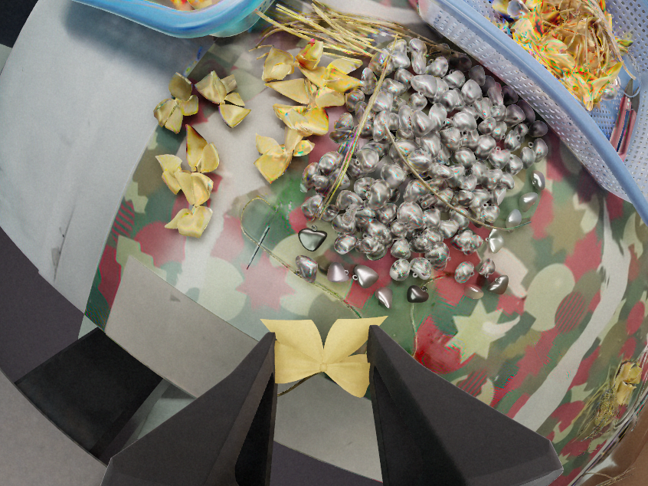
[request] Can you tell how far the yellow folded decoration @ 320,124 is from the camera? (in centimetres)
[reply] It's about 18.5 cm away.
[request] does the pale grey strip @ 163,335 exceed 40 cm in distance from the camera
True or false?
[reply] False
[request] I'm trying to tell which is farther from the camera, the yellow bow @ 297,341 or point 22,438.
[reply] It would be point 22,438.
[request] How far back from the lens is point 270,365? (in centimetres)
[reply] Looks like 9.4 cm.
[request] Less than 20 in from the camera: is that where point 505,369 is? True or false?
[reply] True
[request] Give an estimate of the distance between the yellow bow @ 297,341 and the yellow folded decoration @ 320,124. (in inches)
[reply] It's about 5.2 in.
